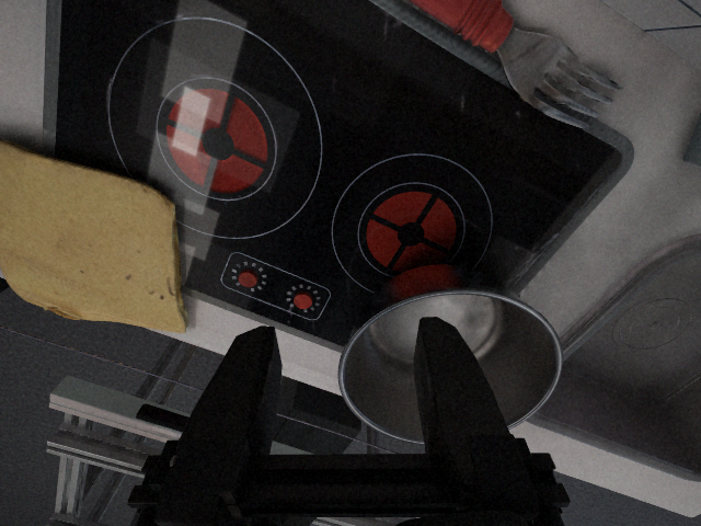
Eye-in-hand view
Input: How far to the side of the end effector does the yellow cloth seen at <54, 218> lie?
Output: 6 in left.
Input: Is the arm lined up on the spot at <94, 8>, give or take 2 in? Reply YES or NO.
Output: NO.
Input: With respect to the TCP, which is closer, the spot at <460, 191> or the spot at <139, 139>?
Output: The spot at <460, 191>.
